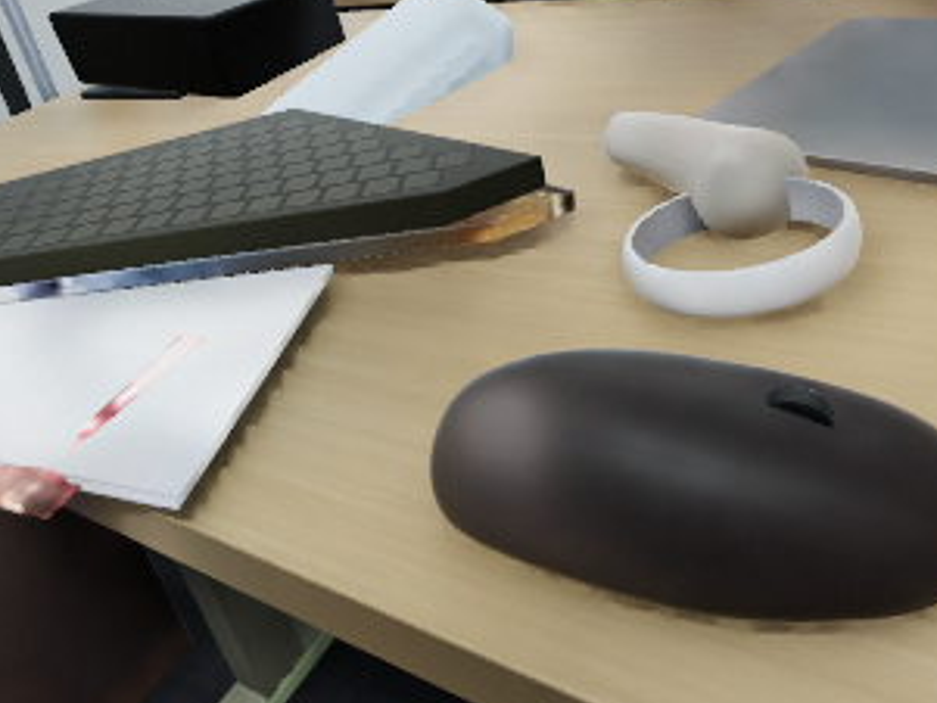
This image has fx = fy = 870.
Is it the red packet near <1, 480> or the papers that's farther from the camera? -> The papers.
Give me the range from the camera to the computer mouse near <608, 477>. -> 204mm.
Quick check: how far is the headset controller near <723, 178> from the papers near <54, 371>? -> 283mm.
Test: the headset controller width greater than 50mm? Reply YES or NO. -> YES.
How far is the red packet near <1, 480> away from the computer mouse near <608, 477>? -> 215mm.
